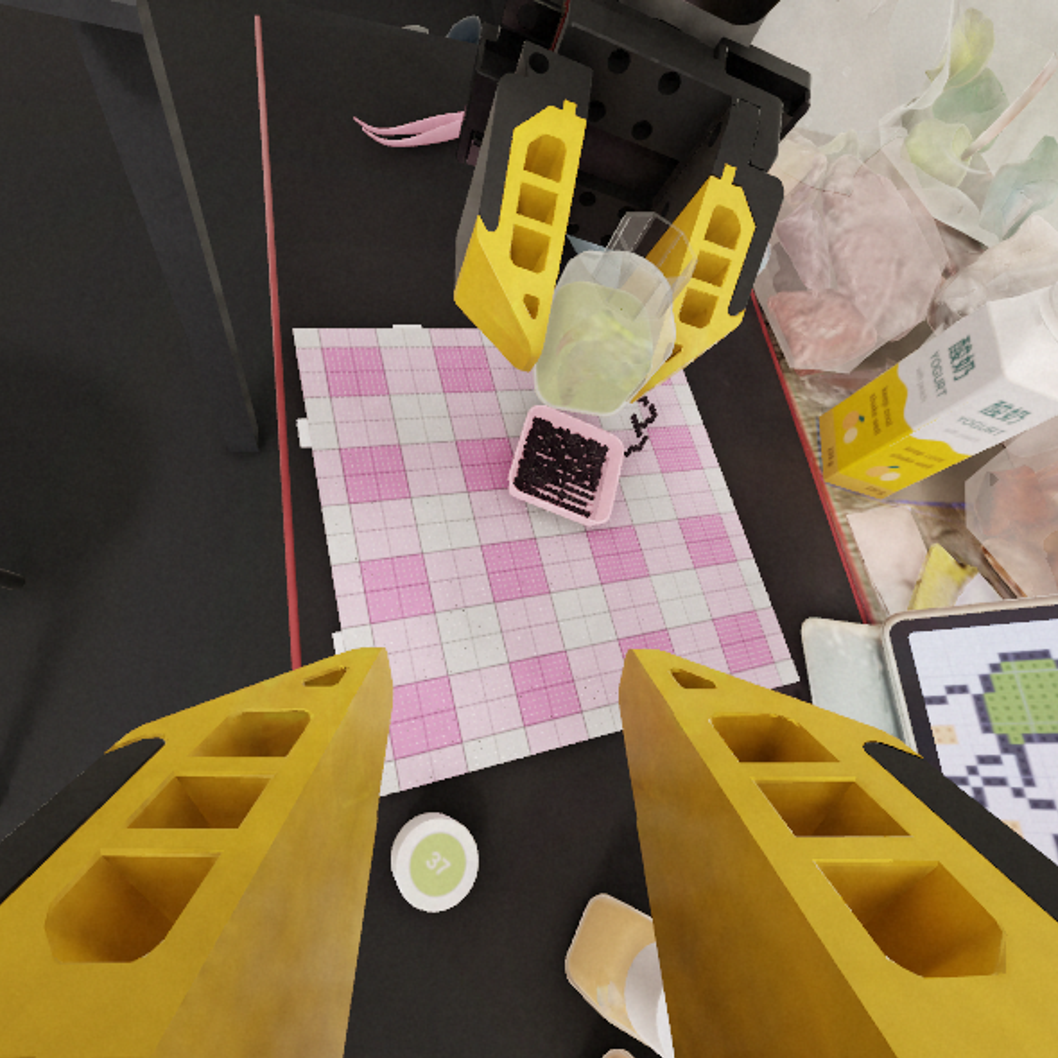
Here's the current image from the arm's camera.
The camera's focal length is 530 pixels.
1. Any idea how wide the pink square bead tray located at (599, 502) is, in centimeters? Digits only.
5.1
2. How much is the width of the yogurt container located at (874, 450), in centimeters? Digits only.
6.2
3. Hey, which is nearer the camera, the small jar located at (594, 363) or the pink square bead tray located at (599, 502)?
small jar
